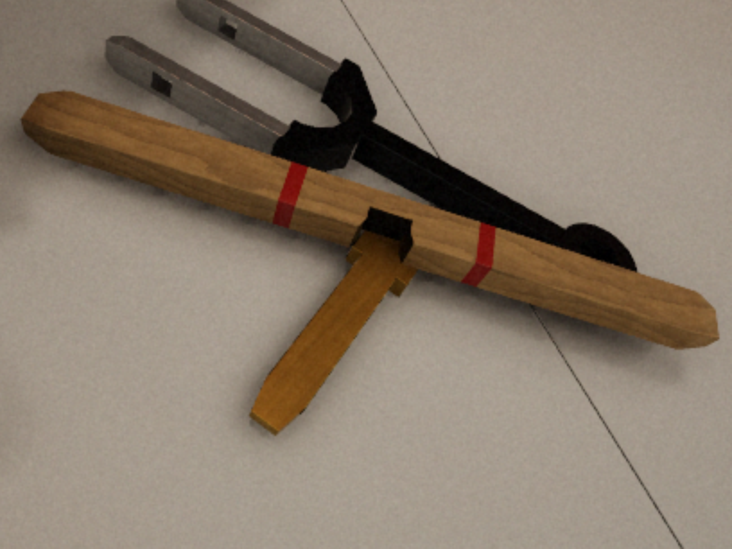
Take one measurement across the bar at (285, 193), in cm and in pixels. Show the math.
Actual size ≈ 16.6 cm
Edge pixels: (25, 111), (717, 330)
Apparent size = √((717 − 25)² + (330 − 111)²) = 726 px
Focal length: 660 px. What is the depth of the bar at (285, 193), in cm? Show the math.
Distance = focal length × actual size / apparent size = 660 × 16.6 / 726 = 15.1 cm
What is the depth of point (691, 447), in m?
0.159
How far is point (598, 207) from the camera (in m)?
0.205
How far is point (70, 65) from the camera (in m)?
0.172
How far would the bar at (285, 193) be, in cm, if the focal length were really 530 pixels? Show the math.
Distance = focal length × actual size / apparent size = 530 × 16.6 / 726 = 12.1 cm
